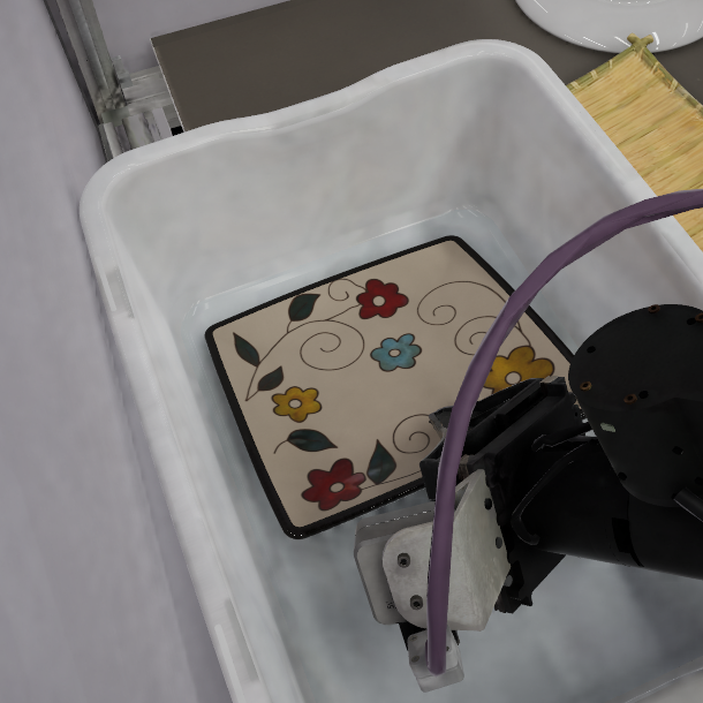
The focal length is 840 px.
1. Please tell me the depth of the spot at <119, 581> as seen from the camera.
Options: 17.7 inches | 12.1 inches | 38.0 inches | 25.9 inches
12.1 inches
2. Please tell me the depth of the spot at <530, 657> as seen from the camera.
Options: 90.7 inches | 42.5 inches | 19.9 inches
19.9 inches
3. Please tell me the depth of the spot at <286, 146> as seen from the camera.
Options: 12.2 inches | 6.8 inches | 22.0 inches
22.0 inches
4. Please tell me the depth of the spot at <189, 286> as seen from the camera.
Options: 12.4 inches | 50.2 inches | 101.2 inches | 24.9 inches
24.9 inches
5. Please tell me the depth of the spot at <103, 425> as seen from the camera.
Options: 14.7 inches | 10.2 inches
14.7 inches
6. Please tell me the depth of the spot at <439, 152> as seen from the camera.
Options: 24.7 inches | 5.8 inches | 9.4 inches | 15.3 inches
24.7 inches
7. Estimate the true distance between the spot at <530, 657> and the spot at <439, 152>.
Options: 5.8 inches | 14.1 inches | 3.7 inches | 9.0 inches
14.1 inches
